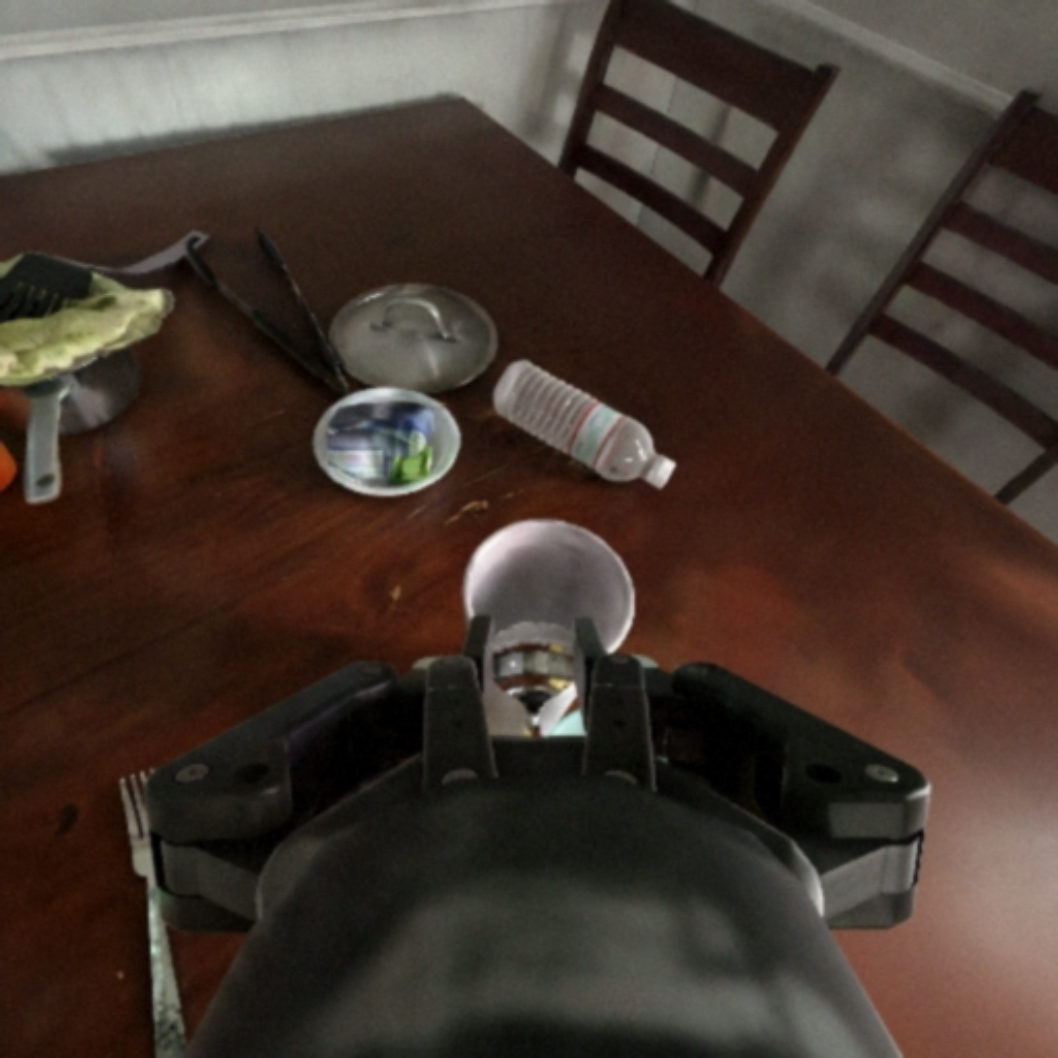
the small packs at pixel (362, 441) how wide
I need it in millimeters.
88
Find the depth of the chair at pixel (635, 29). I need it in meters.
1.02
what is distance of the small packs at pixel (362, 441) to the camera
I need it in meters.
0.54
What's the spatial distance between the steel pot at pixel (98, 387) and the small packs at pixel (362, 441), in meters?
0.26
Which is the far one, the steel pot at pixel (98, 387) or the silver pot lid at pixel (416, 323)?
silver pot lid
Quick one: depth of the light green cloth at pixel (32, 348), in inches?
21
